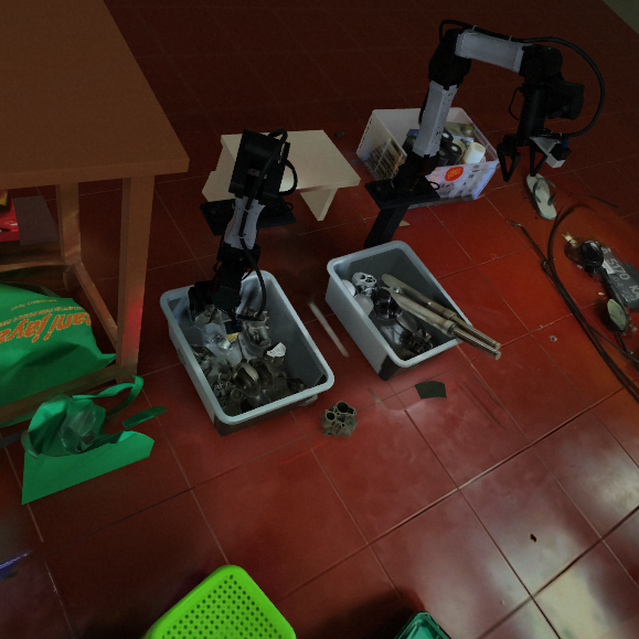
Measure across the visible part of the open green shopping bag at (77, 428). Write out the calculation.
True size ≈ 17.9 cm
Opposite edges: (64, 394), (96, 476)
Size in the image = sqrt((96 - 64)^2 + (476 - 394)^2) = 88 px
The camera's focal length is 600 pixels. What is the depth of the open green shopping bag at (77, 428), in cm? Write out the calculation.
Depth = focal length * true size / size in the image = 600 * 17.9 / 88 = 122.0 cm
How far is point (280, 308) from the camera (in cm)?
155.2
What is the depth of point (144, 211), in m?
0.965
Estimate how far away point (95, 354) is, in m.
1.341
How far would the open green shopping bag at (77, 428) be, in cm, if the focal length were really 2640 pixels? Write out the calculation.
Depth = focal length * true size / size in the image = 2640 * 17.9 / 88 = 537.0 cm
